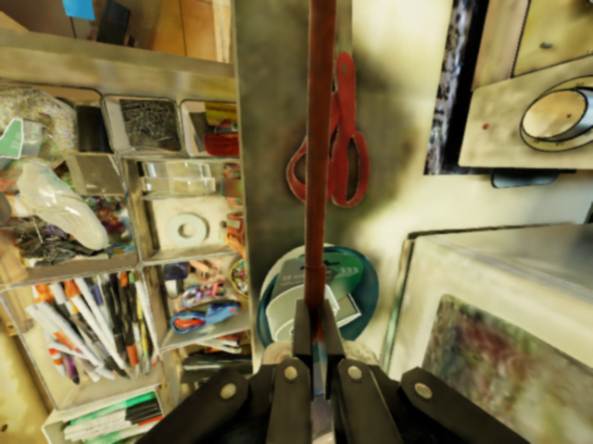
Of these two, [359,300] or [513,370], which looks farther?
[359,300]

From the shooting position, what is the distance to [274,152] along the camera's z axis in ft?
0.57

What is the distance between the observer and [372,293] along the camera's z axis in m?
0.20

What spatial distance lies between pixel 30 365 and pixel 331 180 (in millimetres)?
548

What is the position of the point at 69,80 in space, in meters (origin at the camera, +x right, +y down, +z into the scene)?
(-0.239, -0.149, 0.215)

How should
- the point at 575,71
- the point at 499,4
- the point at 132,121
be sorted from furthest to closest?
the point at 132,121, the point at 499,4, the point at 575,71

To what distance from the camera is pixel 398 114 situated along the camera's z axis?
0.665ft

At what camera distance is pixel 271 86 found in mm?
159

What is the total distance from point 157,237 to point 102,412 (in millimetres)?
319

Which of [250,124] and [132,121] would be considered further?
[132,121]

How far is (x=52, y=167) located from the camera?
0.25 meters

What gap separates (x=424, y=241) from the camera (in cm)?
21.1

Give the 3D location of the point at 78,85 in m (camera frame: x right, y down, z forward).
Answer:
(-0.245, -0.154, 0.230)

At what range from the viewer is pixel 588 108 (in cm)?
11.8

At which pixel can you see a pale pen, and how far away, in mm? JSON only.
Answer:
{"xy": [90, 317], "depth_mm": 303}

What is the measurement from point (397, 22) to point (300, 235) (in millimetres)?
206

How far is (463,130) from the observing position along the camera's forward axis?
0.769 ft

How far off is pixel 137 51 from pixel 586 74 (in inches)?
12.93
